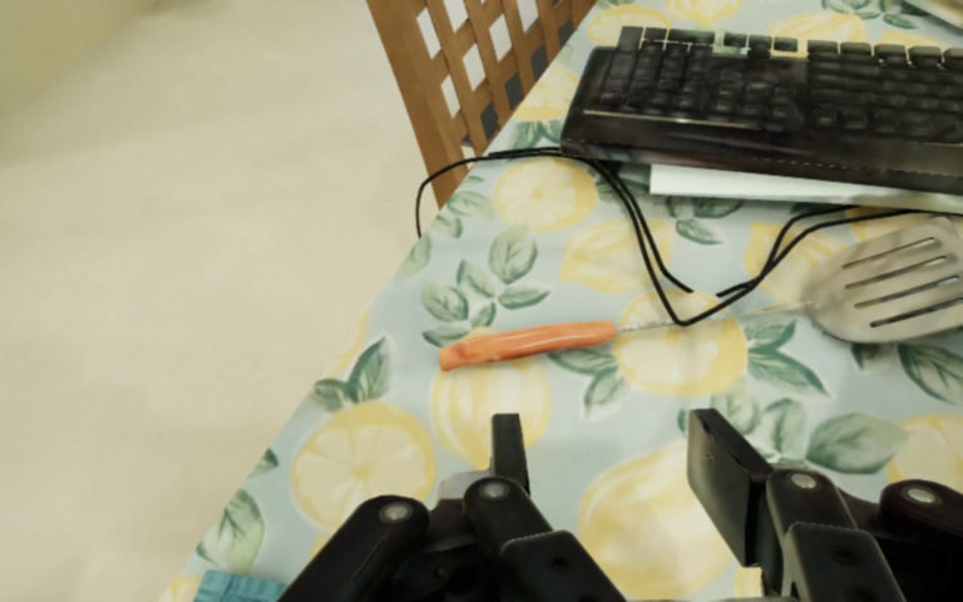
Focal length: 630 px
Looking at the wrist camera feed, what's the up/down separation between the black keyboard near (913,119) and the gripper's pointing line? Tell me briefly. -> Roughly 97 millimeters up.
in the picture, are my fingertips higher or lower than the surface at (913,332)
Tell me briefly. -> In the picture, the fingertips appear lower than the surface at (913,332).
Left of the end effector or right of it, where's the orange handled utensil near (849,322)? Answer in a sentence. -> The answer is right.
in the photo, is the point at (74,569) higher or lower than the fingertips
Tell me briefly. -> In the photo, the point at (74,569) appears lower than the fingertips.
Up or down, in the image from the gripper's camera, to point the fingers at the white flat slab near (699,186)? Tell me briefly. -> Needs to go up.
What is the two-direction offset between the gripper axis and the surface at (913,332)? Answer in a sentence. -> To line the gripper up with the surface at (913,332) in its own frame, it should move 204 millimeters right and 19 millimeters down.
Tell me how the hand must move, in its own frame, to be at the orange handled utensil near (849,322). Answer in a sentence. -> Move the gripper 181 millimeters right, 19 millimeters down and 190 millimeters forward.
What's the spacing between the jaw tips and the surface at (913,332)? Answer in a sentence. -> That's about 266 millimeters.
